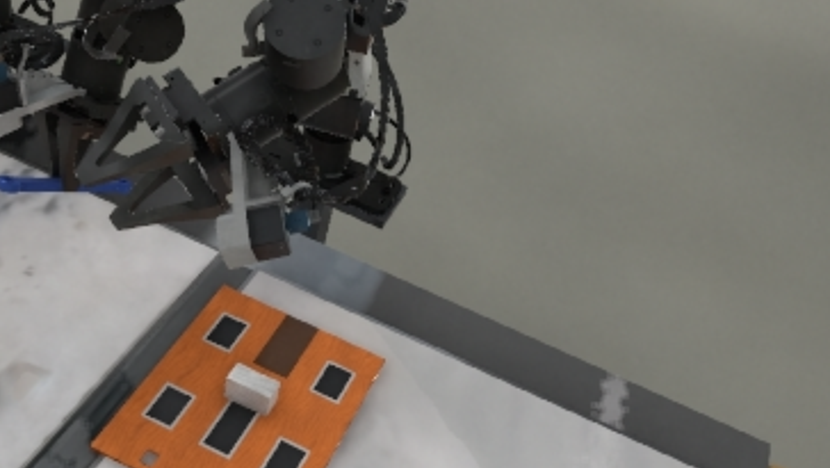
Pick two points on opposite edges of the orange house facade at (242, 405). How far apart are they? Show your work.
Actual size ≈ 18.8 cm
Edges: (160, 362), (332, 453)
Apparent size = √((332 − 160)² + (453 − 362)²) = 195 px
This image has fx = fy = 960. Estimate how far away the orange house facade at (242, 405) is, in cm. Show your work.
Depth = focal length × actual size / apparent size = 960 × 18.8 / 195 = 92.6 cm
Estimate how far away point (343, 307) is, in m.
1.046
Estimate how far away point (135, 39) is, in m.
0.836
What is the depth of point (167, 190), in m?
1.129
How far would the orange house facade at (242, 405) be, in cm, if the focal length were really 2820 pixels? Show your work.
Depth = focal length × actual size / apparent size = 2820 × 18.8 / 195 = 271.9 cm
